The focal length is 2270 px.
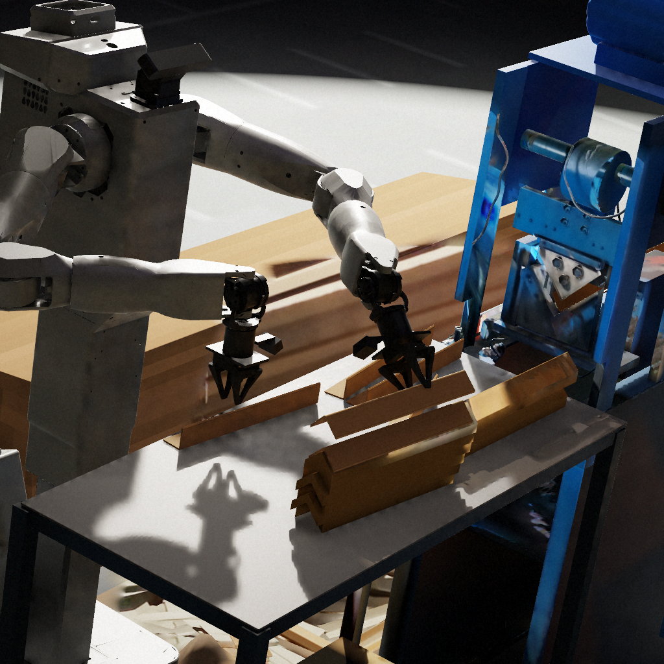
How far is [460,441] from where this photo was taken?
4206mm

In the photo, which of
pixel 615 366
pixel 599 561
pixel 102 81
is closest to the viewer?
pixel 102 81

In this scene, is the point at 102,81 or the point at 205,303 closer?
the point at 205,303

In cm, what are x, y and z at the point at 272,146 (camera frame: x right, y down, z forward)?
(-12.2, -37.9, 466.0)

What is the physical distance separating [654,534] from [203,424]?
1.585m

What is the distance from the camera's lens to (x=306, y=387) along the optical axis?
4418mm

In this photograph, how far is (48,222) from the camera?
468.0cm

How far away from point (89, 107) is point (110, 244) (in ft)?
0.911

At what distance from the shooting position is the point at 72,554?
493.9 centimetres

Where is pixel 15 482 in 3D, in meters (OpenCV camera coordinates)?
(-0.709, 0.337, 5.098)

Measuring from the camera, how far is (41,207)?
14.092 feet

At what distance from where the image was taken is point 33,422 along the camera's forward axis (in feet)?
15.921

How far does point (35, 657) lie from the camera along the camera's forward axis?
507.4cm

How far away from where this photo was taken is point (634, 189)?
4.645 metres

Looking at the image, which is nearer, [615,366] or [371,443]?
[371,443]

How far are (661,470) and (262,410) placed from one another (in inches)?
52.14

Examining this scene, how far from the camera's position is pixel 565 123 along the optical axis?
507.6 cm

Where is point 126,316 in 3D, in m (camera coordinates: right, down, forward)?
(-0.426, -0.033, 4.706)

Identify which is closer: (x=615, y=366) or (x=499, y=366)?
(x=615, y=366)

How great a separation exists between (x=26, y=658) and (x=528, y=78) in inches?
66.96

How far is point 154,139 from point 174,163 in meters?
0.094

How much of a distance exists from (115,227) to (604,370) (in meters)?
1.086

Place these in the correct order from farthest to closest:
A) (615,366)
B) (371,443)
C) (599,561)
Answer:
(599,561) → (615,366) → (371,443)
